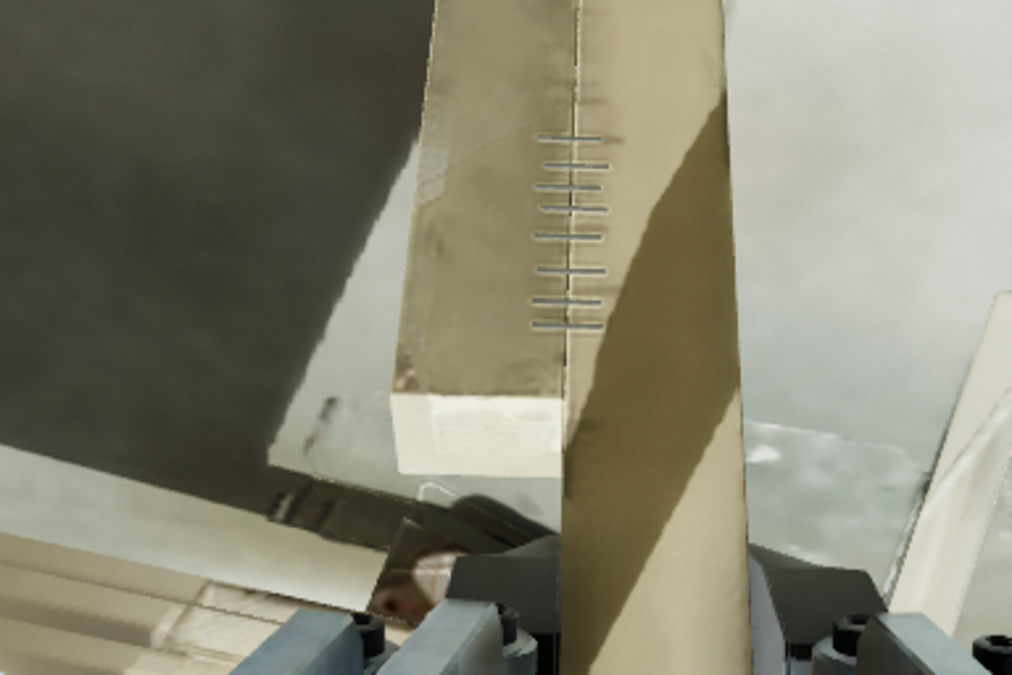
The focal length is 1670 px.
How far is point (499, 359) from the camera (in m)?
0.231
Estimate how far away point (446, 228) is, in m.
0.247
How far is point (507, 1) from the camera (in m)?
0.279
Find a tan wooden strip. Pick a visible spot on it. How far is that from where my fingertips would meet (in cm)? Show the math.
Where the fingertips would meet: pixel (648, 556), depth ≈ 23.1 cm
Tan wooden strip: pixel (554, 199), depth ≈ 25.1 cm
Forward = object depth - fingertip depth = 25.1 - 23.1 = 2.0 cm
Right of the fingertips ≈ -1.3 cm
Down from the fingertips ≈ -4.9 cm
Distance = sqrt(forward^2 + right^2 + down^2) = sqrt(2.0^2 + (-1.3)^2 + (-4.9)^2) = 5.4 cm
